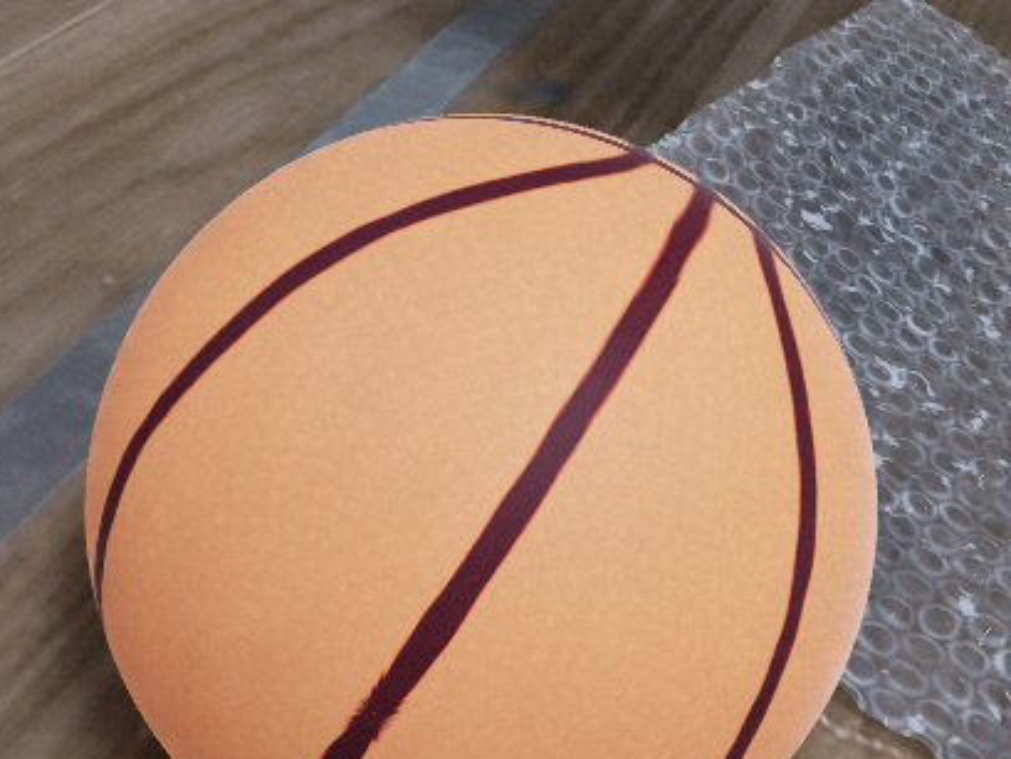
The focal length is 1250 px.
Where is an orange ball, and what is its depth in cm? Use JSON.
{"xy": [537, 552], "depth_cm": 13.6}
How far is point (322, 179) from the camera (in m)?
0.16
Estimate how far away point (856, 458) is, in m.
0.16
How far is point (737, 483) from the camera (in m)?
0.14
